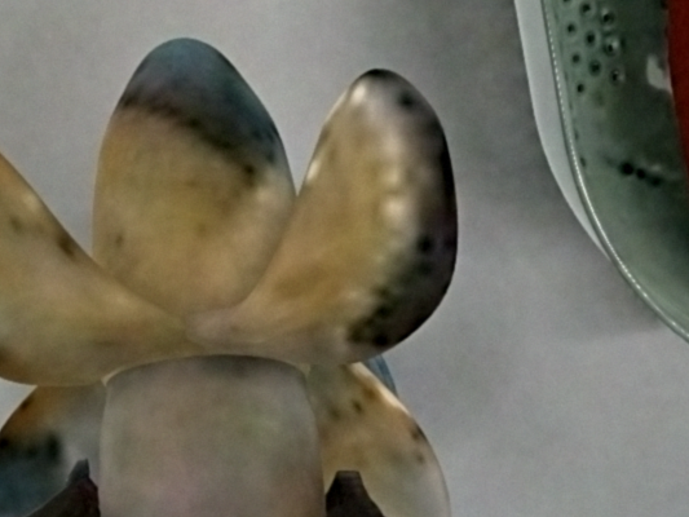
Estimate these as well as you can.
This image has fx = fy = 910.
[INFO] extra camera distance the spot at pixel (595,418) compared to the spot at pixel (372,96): 21.4 cm
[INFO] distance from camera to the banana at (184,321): 14.2 cm
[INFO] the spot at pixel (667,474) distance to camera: 34.5 cm
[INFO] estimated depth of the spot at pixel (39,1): 29.2 cm
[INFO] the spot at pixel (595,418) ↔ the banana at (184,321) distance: 23.3 cm
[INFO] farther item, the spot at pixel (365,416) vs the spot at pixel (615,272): the spot at pixel (615,272)
